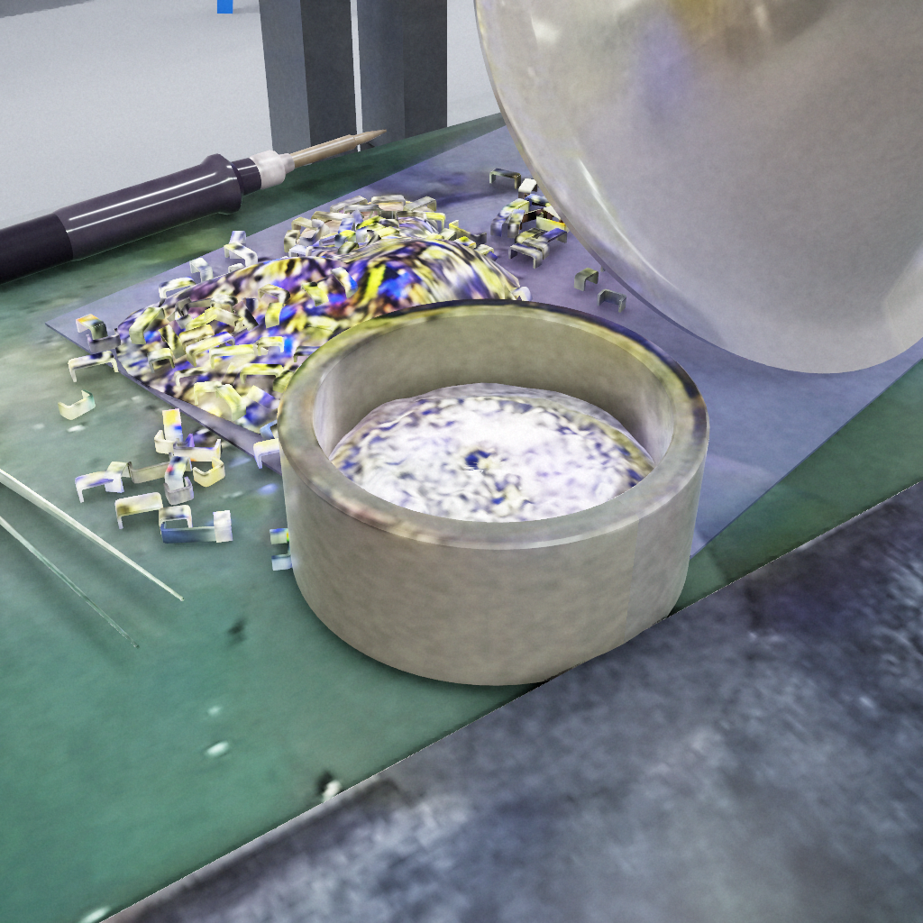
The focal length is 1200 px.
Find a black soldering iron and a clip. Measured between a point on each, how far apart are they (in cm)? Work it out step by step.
Black soldering iron: at (190, 186), depth ≈ 44.5 cm
Clip: at (220, 523), depth ≈ 31.1 cm
Difference across the image ≈ 12.4 cm
Depth difference = 44.5 - 31.1 = 13.4 cm
Total distance = √(difference across the image² + depth difference²) = √(12.4² + 13.4²) = 18.3 cm
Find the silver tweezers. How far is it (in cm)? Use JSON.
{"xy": [20, 486], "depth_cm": 31.5}
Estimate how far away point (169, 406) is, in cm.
36.2
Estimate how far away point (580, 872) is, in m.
0.23
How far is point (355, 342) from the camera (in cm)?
30.6
